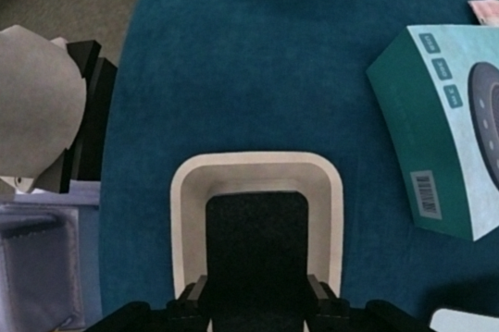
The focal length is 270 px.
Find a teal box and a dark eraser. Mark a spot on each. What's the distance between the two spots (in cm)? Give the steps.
Teal box: pixel (469, 153), depth ≈ 13.8 cm
Dark eraser: pixel (275, 263), depth ≈ 13.6 cm
Offset in the image plane ≈ 15.5 cm
Depth offset = 13.8 - 13.6 = 0.2 cm
Distance = √(offset in the image plane² + depth offset²) = √(15.5² + 0.2²) = 15.5 cm
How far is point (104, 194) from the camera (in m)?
0.239
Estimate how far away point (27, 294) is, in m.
0.278
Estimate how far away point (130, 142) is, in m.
0.235
